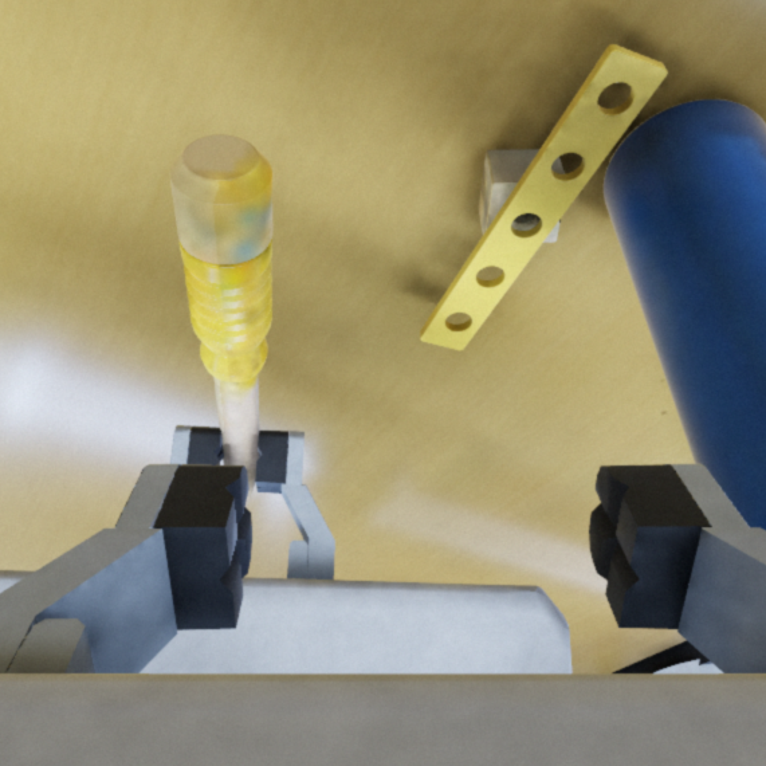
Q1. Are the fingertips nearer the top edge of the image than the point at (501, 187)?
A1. no

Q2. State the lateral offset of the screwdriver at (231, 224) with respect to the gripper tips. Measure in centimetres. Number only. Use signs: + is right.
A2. -3.8

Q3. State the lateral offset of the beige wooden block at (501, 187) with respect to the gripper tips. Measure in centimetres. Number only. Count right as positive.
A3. 4.4

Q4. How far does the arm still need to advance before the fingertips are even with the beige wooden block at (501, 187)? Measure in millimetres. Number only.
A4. 200

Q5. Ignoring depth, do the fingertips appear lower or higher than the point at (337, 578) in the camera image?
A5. higher

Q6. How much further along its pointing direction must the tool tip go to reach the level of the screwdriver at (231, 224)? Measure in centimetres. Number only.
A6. 6.1

